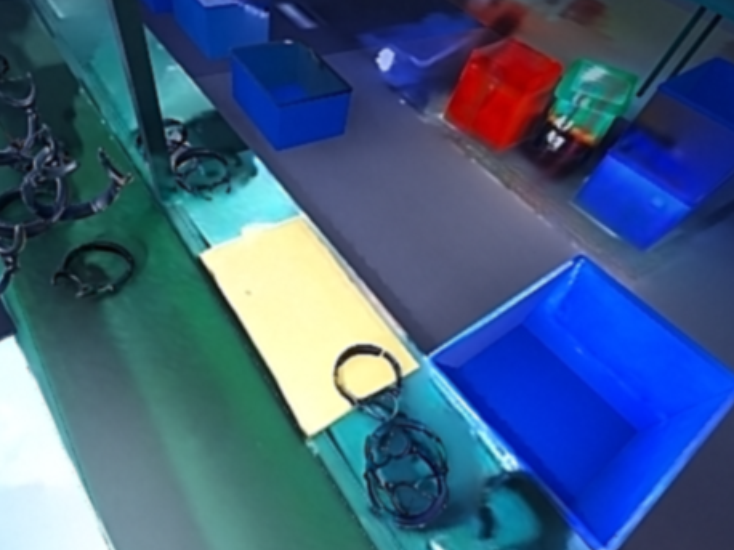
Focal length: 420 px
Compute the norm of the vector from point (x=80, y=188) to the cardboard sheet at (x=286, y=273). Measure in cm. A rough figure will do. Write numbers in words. Sixty-six centimetres.
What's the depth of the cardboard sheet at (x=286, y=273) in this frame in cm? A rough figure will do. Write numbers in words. One hundred eleven centimetres.
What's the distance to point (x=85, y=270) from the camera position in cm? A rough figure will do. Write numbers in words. One hundred centimetres.
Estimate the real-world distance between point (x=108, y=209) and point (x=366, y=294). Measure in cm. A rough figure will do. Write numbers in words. Seventy-six centimetres.
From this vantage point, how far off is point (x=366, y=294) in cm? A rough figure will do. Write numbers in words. One hundred thirteen centimetres.
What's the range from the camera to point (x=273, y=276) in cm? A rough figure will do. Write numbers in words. One hundred ten centimetres.
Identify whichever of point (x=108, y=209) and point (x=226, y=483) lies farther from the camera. Point (x=108, y=209).
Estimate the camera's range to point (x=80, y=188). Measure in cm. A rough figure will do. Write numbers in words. One hundred seventeen centimetres.
